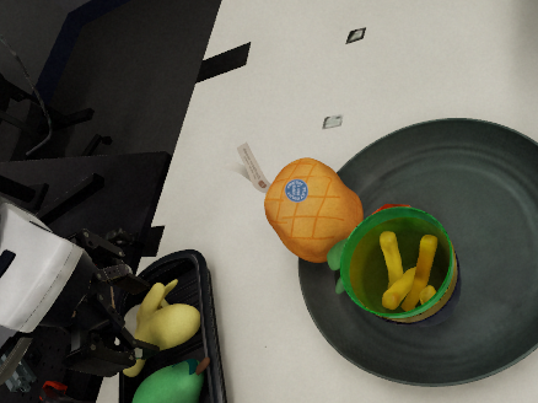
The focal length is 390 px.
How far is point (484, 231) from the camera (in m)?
0.354
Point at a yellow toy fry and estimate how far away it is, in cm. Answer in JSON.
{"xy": [428, 259], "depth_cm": 29.0}
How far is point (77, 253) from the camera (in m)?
0.269
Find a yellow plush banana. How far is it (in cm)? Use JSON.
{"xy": [156, 311], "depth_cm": 45.1}
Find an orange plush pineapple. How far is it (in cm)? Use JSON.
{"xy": [308, 221], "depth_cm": 33.8}
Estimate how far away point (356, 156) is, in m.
0.417
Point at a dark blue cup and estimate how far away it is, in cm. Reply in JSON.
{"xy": [434, 318], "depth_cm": 27.7}
